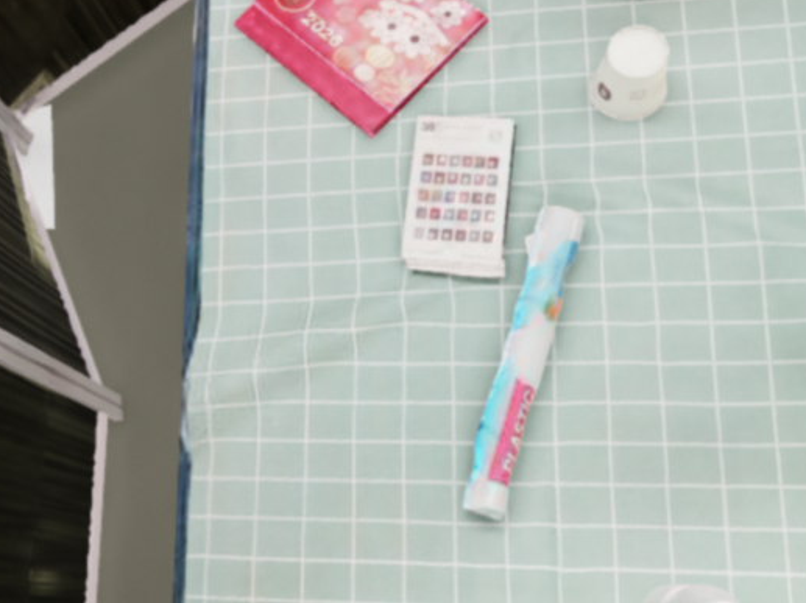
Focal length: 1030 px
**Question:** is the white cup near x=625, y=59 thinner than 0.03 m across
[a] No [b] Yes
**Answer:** [a] No

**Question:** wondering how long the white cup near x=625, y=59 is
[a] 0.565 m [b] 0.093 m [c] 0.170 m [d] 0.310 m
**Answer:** [b] 0.093 m

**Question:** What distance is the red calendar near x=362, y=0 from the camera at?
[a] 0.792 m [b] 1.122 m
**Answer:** [b] 1.122 m

